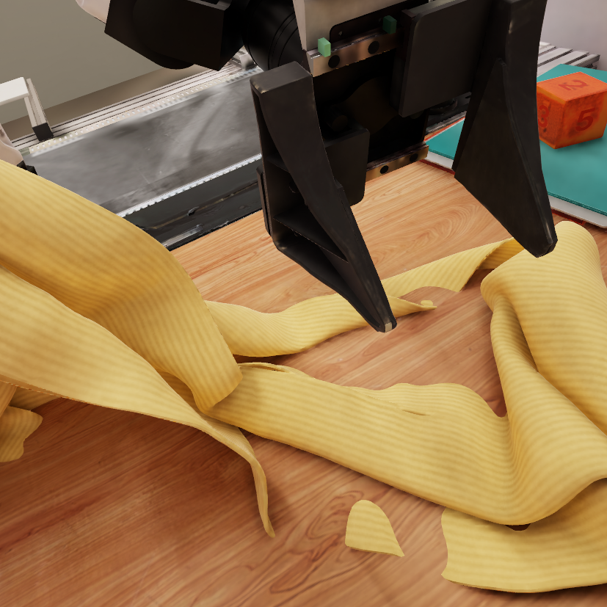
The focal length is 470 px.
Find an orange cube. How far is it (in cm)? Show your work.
Pixel: (564, 110)
Opposite edges: (568, 74), (585, 141)
Apparent size = sqrt((585 - 568)^2 + (141 - 74)^2) = 69 px
Physical size: about 8.4 cm
Distance = focal length * physical size / apparent size = 470 * 8.4 / 69 = 57.2 cm
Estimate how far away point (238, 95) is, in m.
0.933
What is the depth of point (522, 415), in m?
0.295
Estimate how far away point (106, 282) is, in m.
0.311
